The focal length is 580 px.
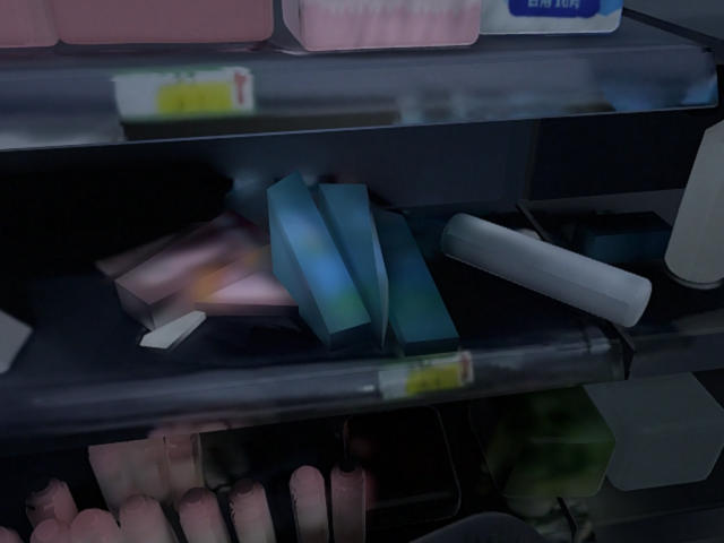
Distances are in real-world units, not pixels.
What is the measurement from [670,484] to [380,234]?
51.1cm

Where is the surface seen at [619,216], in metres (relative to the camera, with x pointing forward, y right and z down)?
(0.701, 0.311, -0.066)

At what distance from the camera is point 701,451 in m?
0.727

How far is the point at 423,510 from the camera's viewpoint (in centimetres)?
70.9

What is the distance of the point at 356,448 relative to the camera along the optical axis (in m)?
0.767

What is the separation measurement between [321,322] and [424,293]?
0.366ft

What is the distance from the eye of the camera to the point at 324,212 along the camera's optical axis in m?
0.622

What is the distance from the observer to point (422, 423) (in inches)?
31.33

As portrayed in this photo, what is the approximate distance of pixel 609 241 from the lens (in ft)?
2.195

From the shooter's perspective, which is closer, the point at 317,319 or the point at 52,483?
the point at 317,319

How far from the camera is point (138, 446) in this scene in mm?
684

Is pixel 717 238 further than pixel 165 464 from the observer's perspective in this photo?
No

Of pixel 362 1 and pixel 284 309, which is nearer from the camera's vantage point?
pixel 362 1

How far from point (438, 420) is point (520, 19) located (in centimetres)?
54.0

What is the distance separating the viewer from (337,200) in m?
0.606

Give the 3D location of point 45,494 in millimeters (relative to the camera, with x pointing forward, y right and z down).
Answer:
(634, -345, 244)

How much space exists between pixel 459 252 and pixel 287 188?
0.209m
